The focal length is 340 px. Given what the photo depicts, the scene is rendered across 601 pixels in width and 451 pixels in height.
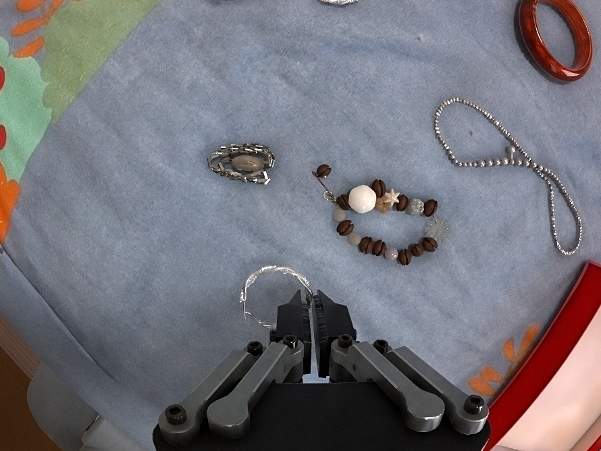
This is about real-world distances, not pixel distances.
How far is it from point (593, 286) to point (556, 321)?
4.6cm

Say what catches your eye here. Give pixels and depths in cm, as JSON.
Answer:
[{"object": "reddish-brown bangle", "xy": [540, 52], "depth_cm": 18.0}, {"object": "brown beaded bracelet", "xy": [436, 234], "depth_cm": 22.3}, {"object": "silver metal jewelry", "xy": [256, 168], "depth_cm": 21.5}, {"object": "silver twisted hoop", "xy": [270, 325], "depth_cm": 18.9}, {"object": "silver beaded necklace", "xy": [498, 162], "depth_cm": 20.6}]

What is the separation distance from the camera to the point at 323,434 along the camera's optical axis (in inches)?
3.07

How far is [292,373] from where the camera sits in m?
0.121

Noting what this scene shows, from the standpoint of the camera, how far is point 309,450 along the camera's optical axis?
0.238 feet

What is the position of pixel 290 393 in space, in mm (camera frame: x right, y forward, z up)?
(-3, 94, -50)

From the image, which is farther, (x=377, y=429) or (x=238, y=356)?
(x=238, y=356)

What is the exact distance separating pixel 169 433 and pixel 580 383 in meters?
0.398

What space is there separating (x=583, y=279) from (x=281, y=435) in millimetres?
294

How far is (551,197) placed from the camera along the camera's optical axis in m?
0.213

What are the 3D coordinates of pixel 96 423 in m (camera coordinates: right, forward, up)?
(-0.373, 0.482, -0.366)

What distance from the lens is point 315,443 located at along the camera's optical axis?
75 millimetres

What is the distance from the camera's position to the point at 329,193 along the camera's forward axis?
8.75 inches

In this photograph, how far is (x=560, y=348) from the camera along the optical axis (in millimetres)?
219

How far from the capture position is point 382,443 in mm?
74

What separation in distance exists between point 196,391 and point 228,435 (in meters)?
0.016

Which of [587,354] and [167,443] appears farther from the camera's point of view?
[587,354]
